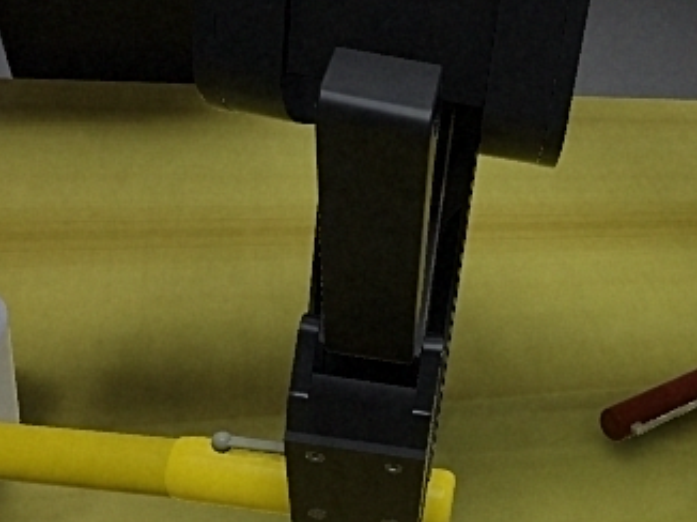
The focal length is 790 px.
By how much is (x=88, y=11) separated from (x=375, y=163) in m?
0.472

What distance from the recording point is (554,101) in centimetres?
11.2

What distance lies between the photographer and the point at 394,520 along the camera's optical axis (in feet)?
0.511

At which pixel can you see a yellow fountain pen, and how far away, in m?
[142,467], 0.179 m

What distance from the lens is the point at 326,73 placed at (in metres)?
0.114

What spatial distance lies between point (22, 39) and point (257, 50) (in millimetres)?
476

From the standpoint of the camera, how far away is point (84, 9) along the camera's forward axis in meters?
0.541

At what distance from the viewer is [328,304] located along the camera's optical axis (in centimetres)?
13.6

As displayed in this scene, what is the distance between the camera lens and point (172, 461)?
0.584 feet

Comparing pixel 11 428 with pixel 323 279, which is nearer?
pixel 323 279

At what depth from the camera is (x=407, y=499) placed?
15.0 centimetres

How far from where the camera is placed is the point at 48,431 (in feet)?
0.615

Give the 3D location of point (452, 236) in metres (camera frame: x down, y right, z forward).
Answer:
(-0.004, 0.020, 0.146)

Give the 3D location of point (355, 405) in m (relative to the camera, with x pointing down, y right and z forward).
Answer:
(0.026, 0.002, 0.142)

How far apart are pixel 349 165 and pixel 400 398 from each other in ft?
0.153

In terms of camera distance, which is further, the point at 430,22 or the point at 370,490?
the point at 370,490

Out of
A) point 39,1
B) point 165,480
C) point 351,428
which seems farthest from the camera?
point 39,1
